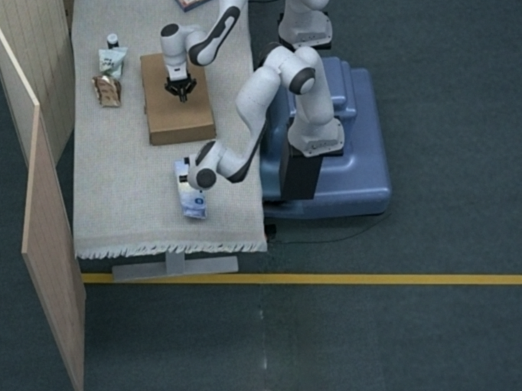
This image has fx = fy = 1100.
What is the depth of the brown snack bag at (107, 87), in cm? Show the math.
Actual size ≈ 12.0 cm
Opposite edges: (107, 76), (107, 106)
Apparent size = 106 − 76 = 30 px
Distance = focal length × actual size ÷ apparent size = 1100 × 12.0 ÷ 30 = 440.0 cm
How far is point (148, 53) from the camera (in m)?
4.54
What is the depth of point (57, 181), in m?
3.76
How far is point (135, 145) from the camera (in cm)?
435.0
